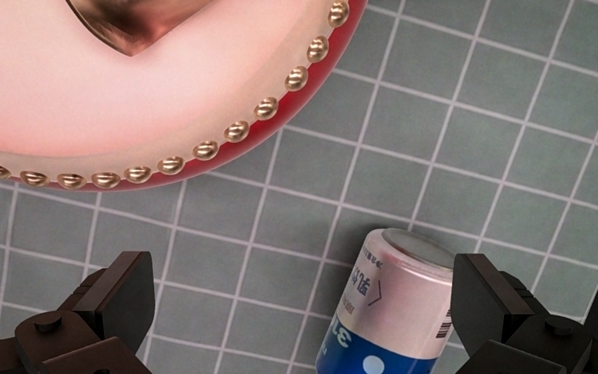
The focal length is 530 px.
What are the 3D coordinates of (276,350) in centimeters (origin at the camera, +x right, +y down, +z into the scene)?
(-1.5, 11.1, 35.6)

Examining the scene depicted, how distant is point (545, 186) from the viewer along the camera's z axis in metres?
0.337

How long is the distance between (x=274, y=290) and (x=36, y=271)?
5.89 inches

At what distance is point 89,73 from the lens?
171 millimetres

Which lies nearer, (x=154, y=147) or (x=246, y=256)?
(x=154, y=147)

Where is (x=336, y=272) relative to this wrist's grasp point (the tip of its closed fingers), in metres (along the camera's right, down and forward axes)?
(0.023, 0.030, 0.188)

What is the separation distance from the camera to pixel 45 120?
17.4 cm

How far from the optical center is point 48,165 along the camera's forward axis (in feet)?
0.602

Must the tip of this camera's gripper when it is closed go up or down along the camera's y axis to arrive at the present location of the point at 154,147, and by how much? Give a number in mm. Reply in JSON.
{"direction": "up", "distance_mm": 40}

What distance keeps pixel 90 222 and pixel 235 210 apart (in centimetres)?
8.9

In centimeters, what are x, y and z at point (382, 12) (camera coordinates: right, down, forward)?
(4.8, -10.0, 30.2)

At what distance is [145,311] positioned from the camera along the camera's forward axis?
0.143 m

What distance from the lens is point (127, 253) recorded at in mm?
142

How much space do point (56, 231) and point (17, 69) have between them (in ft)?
0.579

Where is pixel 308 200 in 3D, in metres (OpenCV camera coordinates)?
(0.006, 0.009, 0.329)

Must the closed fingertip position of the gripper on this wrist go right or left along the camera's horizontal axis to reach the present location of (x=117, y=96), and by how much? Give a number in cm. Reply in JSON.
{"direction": "left", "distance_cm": 6.1}

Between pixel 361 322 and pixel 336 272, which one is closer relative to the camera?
pixel 361 322

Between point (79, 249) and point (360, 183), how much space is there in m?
0.180

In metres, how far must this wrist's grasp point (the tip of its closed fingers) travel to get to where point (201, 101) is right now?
0.067

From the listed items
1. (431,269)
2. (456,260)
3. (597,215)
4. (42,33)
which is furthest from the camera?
(597,215)

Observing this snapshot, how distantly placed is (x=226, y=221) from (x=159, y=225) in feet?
0.135

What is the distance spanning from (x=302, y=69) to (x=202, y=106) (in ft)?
0.126

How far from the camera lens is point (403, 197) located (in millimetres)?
333

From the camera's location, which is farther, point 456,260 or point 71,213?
point 71,213

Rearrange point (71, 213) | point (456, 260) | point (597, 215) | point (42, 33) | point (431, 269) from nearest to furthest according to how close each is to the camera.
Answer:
point (456, 260) < point (42, 33) < point (431, 269) < point (71, 213) < point (597, 215)

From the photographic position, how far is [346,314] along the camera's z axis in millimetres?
303

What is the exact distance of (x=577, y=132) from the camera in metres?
0.329
